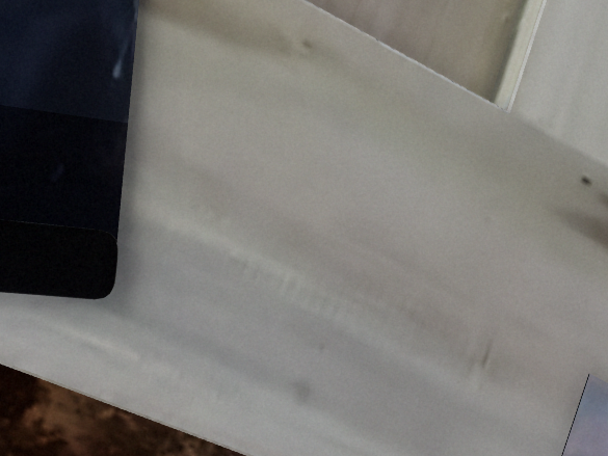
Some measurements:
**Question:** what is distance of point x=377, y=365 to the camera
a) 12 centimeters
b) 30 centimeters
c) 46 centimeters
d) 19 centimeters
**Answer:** b)

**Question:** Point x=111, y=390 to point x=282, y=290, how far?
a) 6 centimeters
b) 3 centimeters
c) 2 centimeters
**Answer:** a)

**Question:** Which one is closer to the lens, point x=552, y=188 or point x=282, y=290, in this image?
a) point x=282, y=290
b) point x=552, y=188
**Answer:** a)

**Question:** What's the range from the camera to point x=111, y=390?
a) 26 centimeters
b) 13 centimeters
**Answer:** a)

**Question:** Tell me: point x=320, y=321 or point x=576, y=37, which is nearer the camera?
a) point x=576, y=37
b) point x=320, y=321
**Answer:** b)

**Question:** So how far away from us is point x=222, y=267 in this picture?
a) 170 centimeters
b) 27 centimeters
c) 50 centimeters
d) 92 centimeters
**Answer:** b)

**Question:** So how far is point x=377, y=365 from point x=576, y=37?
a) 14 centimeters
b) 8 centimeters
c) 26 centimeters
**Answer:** a)

